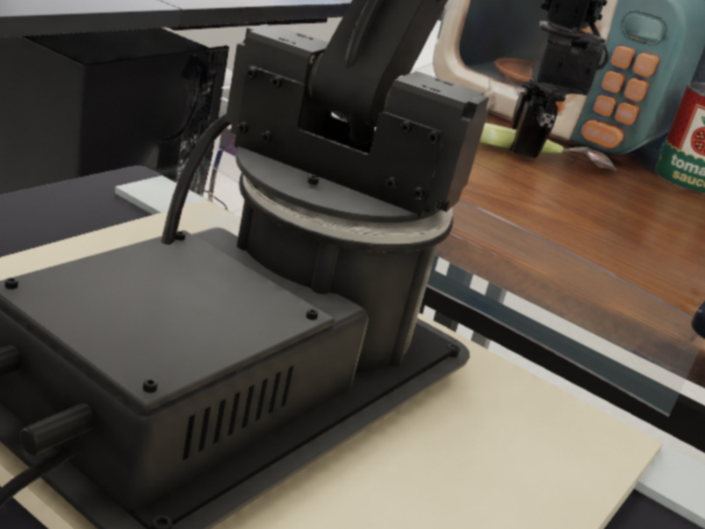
Which lies at a shorter distance from the camera: the tomato sauce can seen at column 700, row 150 or the spot at pixel column 308, row 5?
=> The tomato sauce can seen at column 700, row 150
Tell me the distance from the viewpoint to the utensil seen at column 556, row 148. No need to be exact. Spell it out.
=> Seventy-seven centimetres
Tell me the distance from the camera to the spot at pixel column 666, row 106. No need to be exact. Spell it out.
=> Eighty-two centimetres
How far off is the spot at pixel column 355, row 145 from whoever took this picture? No need to be exact. Spell it out.
=> Thirty-nine centimetres
Compute the depth of the spot at pixel column 635, row 82 in camera coordinates. No need to be exact. Spell it out.
=> Seventy-nine centimetres
Looking at this photo, what's the depth of the spot at pixel column 582, row 65? No need to be exact. Spell it out.
=> Seventy-three centimetres
